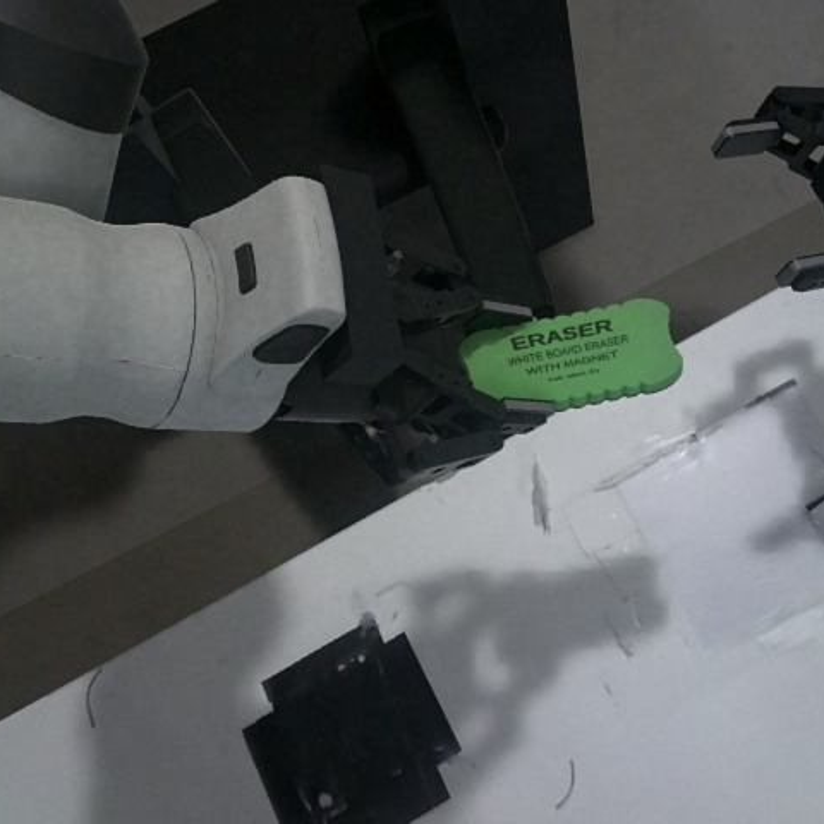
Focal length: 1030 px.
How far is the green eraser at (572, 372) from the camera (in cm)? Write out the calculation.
Physical size: about 5.5 cm
Opposite edges: (561, 315), (580, 408)
Size in pixels = sqrt((580 - 561)^2 + (408 - 315)^2) = 95 px
Distance = focal length * physical size / size in pixels = 1030 * 5.5 / 95 = 59.6 cm
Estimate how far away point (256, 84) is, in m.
1.370
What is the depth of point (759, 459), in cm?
84.5
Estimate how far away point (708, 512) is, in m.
0.837
